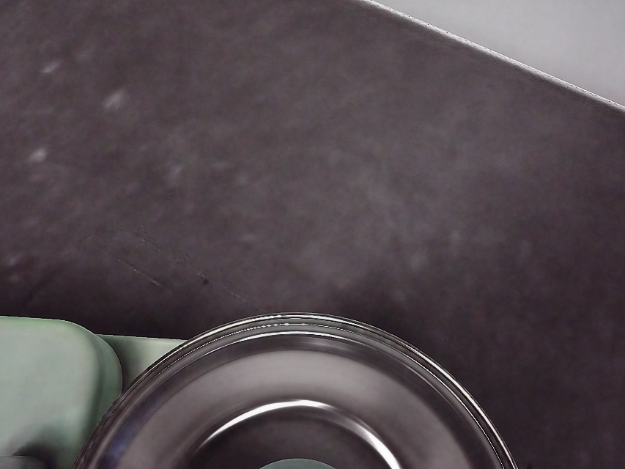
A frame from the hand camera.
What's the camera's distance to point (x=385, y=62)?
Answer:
Estimated at 47.2 centimetres.
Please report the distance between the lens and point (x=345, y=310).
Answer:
It's 37.7 centimetres away.
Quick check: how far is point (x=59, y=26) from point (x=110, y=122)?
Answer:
About 10.9 centimetres, straight-line.
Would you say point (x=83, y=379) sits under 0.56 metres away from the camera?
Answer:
Yes.
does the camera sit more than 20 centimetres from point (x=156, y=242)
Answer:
Yes.
